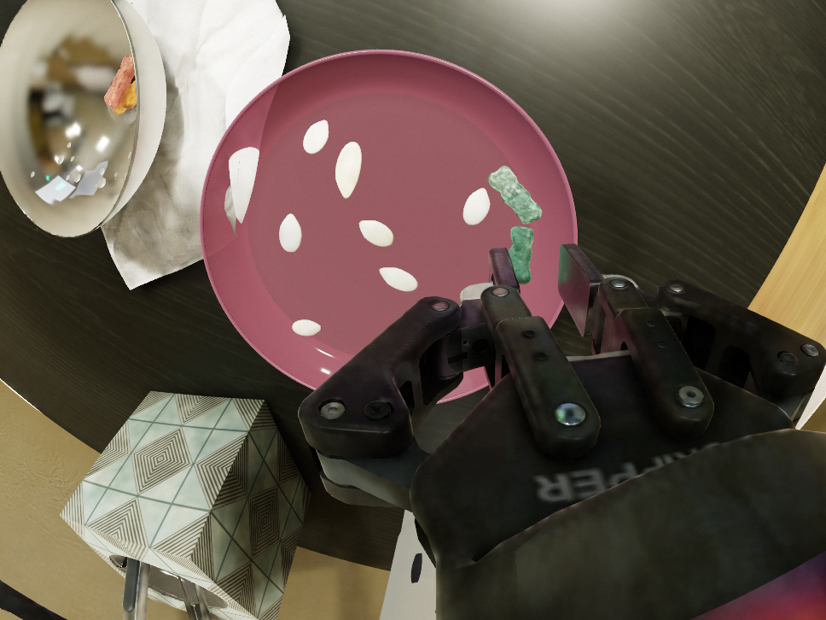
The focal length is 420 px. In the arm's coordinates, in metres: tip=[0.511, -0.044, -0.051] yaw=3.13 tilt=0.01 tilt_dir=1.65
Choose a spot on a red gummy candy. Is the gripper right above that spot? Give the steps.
Red gummy candy: pixel (121, 78)
Spot straight below the gripper: (518, 239)
Error right in the image ≈ -0.194 m
Error up in the image ≈ 0.107 m
Image right, in the arm's axes = (cos(yaw), sin(yaw)) = (cos(3.13), sin(3.13)) = (-1.000, 0.012)
Image up, in the arm's axes = (-sin(yaw), cos(yaw)) = (-0.012, -1.000)
Move = error right × image right + error up × image up = -0.194 × (-1.000, 0.012) + 0.107 × (-0.012, -1.000) = (0.193, -0.109) m
New position = tip + move = (0.511, -0.044) + (0.193, -0.109) = (0.704, -0.153) m
Length of the move = √(0.193² + (-0.109)²) = 0.222 m
Lined up (within 0.02 m)? 0.222 ≥ 0.02, so no
